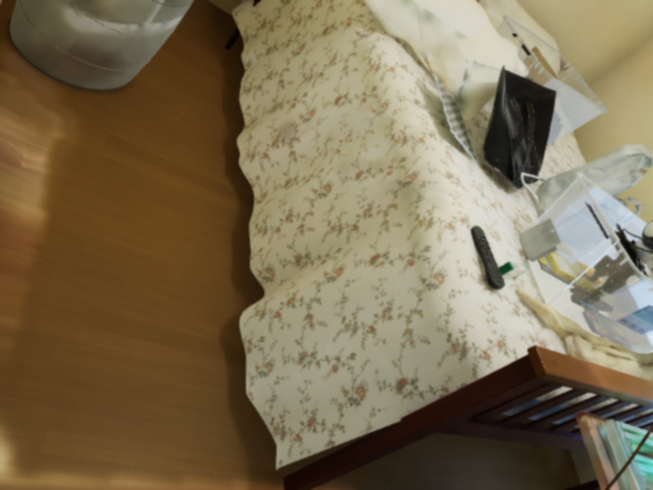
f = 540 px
The camera sees the black remote at pixel (487, 256) at a depth of 1.38 m.
distance from the checkerboard at pixel (450, 113) to the black bag at pixel (511, 141) is roughly 0.22 m
Looking through the camera, the spot at pixel (392, 382) is about 1.34 m away.
The camera sees the black bag at pixel (511, 141) at a depth of 1.74 m.
In the depth comparison of the spot at pixel (394, 376) and the spot at pixel (630, 151), the closer one is the spot at pixel (394, 376).
The spot at pixel (481, 206) is at a depth of 1.57 m.
